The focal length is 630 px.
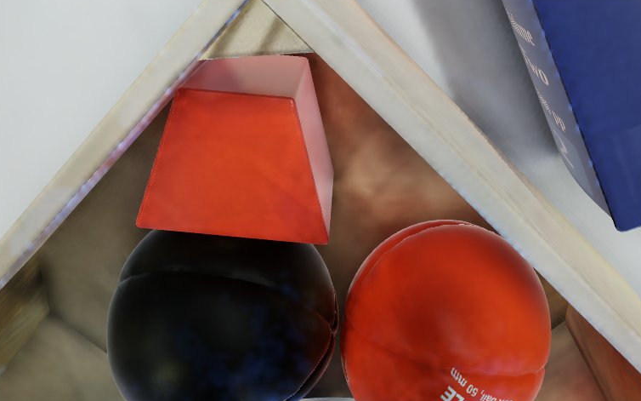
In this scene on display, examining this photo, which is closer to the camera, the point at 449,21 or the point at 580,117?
the point at 580,117

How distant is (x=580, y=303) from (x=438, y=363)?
0.033m

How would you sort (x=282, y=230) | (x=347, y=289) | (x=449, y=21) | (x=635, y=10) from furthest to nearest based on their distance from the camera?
(x=347, y=289) → (x=449, y=21) → (x=282, y=230) → (x=635, y=10)

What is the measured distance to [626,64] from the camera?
0.110 meters

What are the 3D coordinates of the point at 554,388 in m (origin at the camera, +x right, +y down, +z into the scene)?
(0.062, 0.049, 0.166)

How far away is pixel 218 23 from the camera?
94 mm

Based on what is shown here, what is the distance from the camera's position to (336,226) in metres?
0.173

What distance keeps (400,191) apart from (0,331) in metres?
0.110

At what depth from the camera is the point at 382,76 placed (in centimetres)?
9.6

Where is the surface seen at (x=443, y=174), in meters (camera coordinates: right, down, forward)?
(0.020, -0.004, 0.102)

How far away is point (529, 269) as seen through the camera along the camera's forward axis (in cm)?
14.4

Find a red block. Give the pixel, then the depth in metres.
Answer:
[207,156], 0.124 metres

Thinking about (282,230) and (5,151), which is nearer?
(282,230)

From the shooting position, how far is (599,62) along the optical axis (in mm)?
110

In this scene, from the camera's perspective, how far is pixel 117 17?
0.514ft

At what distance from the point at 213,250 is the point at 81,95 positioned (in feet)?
0.207

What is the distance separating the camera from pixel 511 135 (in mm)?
164

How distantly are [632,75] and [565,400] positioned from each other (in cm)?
8.9
